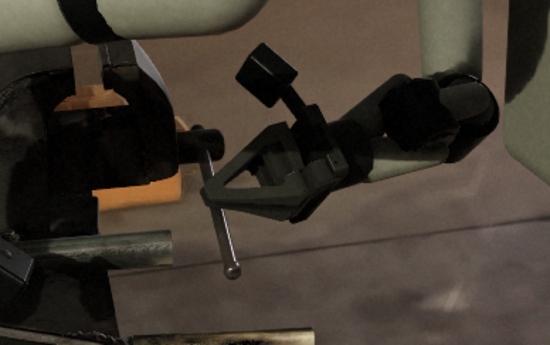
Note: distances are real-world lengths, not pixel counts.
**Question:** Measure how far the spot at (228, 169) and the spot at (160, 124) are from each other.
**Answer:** 87 millimeters

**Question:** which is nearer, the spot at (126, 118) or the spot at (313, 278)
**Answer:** The spot at (126, 118)

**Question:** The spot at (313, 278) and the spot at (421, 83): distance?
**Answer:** 1898 millimeters

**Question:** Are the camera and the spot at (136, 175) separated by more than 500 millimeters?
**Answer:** Yes

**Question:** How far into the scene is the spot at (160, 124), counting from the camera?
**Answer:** 1028 millimeters

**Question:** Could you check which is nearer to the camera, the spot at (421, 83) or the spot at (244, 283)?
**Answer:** The spot at (421, 83)

